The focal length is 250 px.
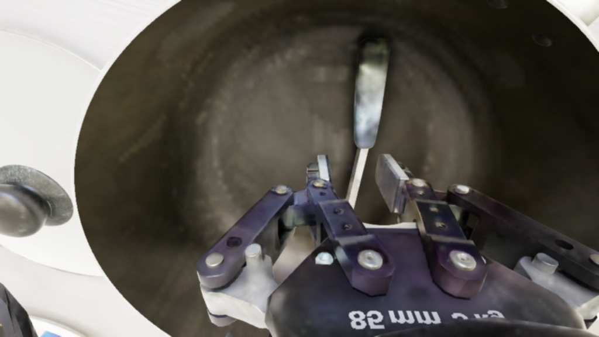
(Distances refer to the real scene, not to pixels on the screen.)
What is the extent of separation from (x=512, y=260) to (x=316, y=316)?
8.2cm

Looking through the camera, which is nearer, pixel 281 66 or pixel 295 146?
pixel 281 66

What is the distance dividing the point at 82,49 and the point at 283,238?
0.651ft

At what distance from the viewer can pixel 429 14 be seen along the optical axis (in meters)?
0.126

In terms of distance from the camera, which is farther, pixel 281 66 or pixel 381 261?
pixel 281 66

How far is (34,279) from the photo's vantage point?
0.305 meters

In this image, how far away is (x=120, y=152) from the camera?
0.128m

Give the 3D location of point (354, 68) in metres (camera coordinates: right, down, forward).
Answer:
(0.038, -0.070, 0.174)

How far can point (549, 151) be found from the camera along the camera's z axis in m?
0.126

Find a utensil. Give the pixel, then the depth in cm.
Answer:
(375, 48), 15.4 cm

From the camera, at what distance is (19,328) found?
6.7cm

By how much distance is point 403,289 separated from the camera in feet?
0.231

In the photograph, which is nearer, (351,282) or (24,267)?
(351,282)

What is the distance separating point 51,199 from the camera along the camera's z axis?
0.643 feet

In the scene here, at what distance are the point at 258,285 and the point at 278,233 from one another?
0.042 m

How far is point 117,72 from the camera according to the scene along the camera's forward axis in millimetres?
88

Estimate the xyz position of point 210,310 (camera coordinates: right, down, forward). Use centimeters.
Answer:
(-3.0, 4.8, 8.4)

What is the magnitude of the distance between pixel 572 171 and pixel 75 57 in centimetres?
29.4
